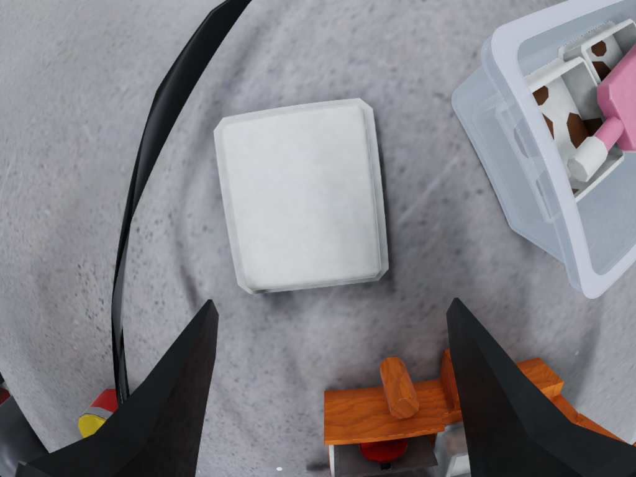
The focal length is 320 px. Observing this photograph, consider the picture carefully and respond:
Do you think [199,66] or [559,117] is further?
[559,117]

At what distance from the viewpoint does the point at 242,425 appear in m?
0.183

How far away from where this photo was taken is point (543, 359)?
17.2 centimetres

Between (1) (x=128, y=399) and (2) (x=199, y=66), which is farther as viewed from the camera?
(2) (x=199, y=66)

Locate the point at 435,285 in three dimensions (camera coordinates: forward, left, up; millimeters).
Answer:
(161, -62, -25)

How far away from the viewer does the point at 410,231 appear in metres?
0.155

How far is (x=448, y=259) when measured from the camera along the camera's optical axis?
158mm

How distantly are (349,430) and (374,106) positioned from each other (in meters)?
0.159

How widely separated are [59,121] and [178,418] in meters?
0.185

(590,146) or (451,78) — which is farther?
(451,78)

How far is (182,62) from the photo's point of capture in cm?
10.6

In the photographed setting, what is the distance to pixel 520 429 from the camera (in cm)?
6.3

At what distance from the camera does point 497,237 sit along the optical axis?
155mm

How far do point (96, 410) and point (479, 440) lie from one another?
21.2 cm

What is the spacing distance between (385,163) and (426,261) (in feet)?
0.178

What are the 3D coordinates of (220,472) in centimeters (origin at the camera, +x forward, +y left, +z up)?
(19.7, 7.7, -18.5)

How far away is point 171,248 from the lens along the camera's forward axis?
15.9cm

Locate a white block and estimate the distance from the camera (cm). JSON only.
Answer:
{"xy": [325, 167], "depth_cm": 12.3}
